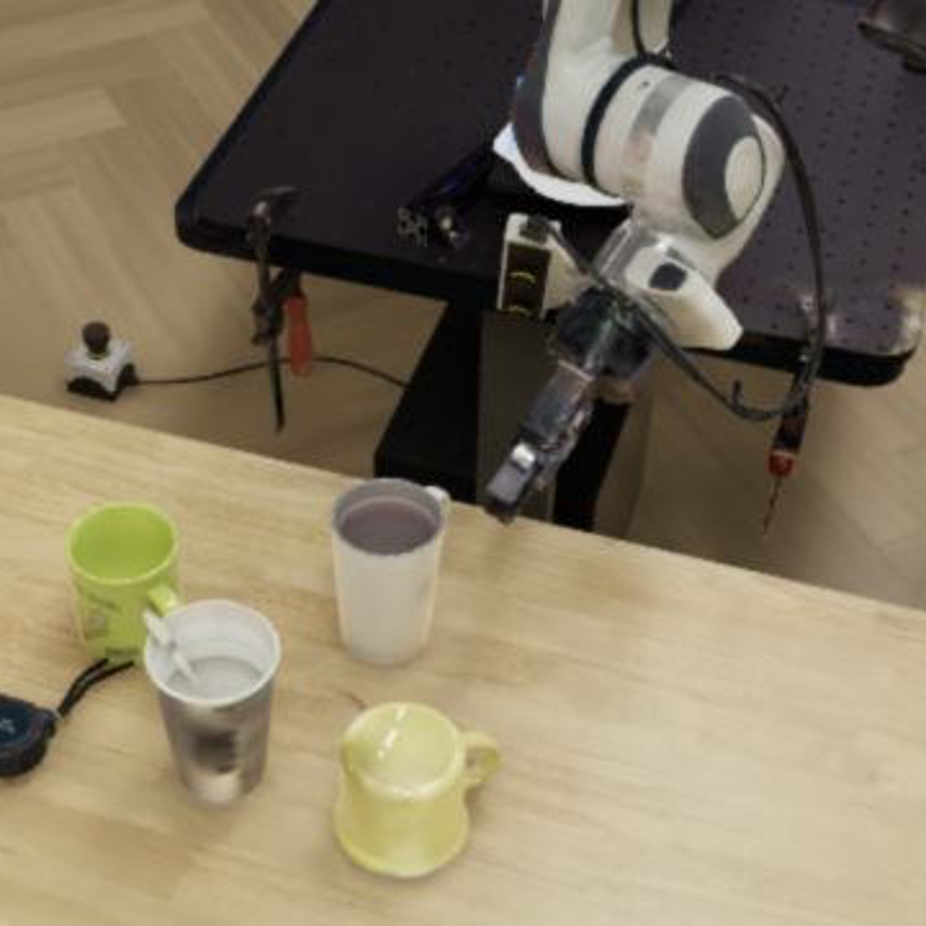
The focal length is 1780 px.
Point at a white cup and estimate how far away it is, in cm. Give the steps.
Pixel: (376, 623)
Edge pixels: (365, 659), (395, 478)
Span in pixels = sqrt((395 - 365)**2 + (659 - 478)**2) = 183 px
Real span ~ 14.4 cm
Distance = focal length * real span / span in pixels = 1780 * 14.4 / 183 = 140.1 cm
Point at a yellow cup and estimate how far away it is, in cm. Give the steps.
Pixel: (389, 834)
Edge pixels: (370, 874), (437, 710)
Span in pixels = sqrt((437 - 370)**2 + (874 - 710)**2) = 177 px
Real span ~ 12.3 cm
Distance = focal length * real span / span in pixels = 1780 * 12.3 / 177 = 123.7 cm
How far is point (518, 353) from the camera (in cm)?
172.1
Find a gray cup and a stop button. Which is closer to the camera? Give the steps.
Gray cup: at (209, 731), depth ~ 120.7 cm
Stop button: at (104, 381), depth ~ 261.6 cm
Comparison: 120.7 < 261.6
Closer: gray cup
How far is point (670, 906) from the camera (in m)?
1.217
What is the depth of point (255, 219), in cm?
162.5
